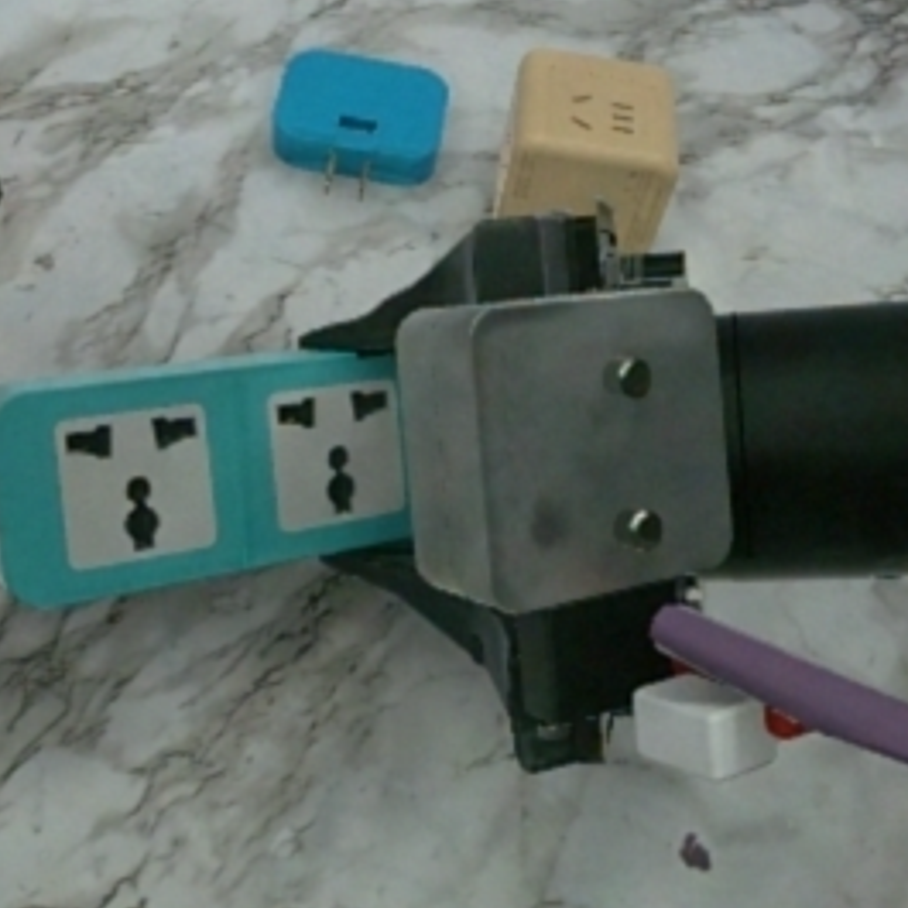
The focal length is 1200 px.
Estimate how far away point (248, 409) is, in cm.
28.6
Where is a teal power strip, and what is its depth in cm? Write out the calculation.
Pixel: (327, 447)
Endpoints: (154, 366), (179, 582)
Apparent size = sqrt((179 - 154)**2 + (582 - 366)**2) = 217 px
Real size ~ 5.0 cm
Depth = focal length * real size / apparent size = 1200 * 5.0 / 217 = 27.6 cm
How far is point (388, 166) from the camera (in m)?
0.450
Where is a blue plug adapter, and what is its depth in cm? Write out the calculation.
Pixel: (378, 118)
Endpoints: (271, 111), (441, 142)
Apparent size = sqrt((441 - 271)**2 + (142 - 111)**2) = 173 px
Real size ~ 6.5 cm
Depth = focal length * real size / apparent size = 1200 * 6.5 / 173 = 45.1 cm
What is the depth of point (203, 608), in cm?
33.6
